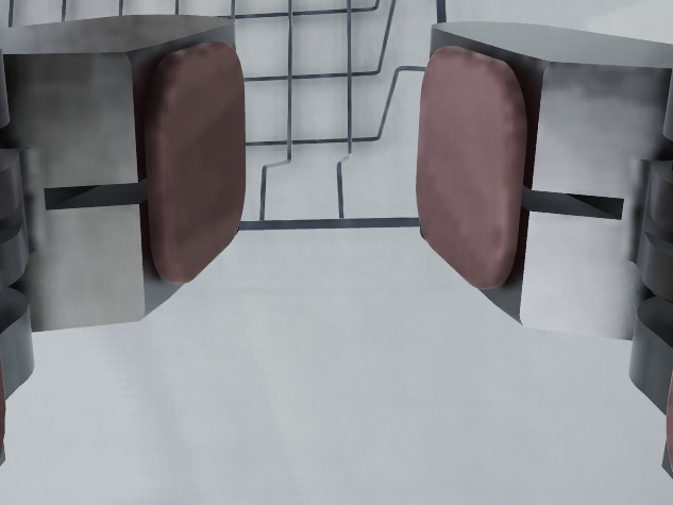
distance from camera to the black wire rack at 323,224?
0.320 metres
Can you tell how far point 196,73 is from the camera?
0.114 metres
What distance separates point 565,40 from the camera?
0.121 metres
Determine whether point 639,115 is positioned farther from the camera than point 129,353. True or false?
false
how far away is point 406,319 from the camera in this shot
0.393 metres
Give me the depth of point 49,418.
0.405 metres
